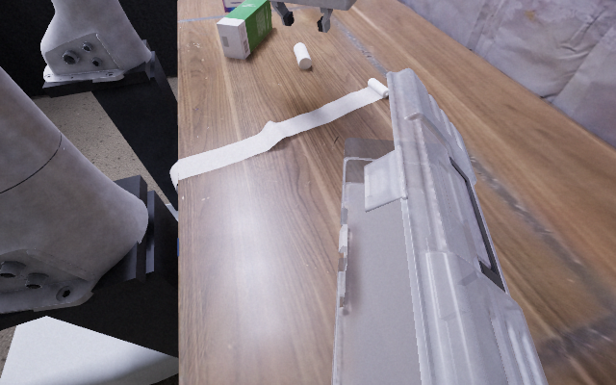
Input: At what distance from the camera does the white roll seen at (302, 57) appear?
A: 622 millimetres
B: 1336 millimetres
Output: A
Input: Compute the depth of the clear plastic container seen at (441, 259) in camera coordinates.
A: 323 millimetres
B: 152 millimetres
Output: B
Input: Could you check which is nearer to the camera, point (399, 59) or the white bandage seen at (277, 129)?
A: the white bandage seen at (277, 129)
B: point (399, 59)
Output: A
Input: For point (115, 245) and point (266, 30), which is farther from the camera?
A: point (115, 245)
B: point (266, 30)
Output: B
